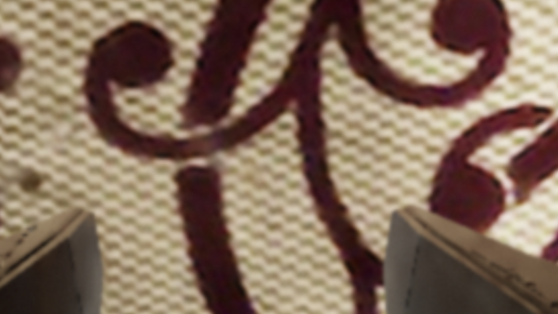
(1) Please tell me the depth of point (433,128) as seen from the camera. Use centimetres.
Solution: Roughly 18.5 cm.
(2) Range to point (105,171)? Use centimetres.
Solution: Roughly 18.5 cm.
(3) If I'm looking through this camera, how far away is point (446,89)? Use centimetres.
Solution: Roughly 18.1 cm.
(4) how far away is point (280,150) from the camera in this shot
Use centimetres.
Solution: Roughly 18.5 cm.
(5) From this vantage point, how far off is point (298,37)? Use centimetres.
Solution: Roughly 17.5 cm.
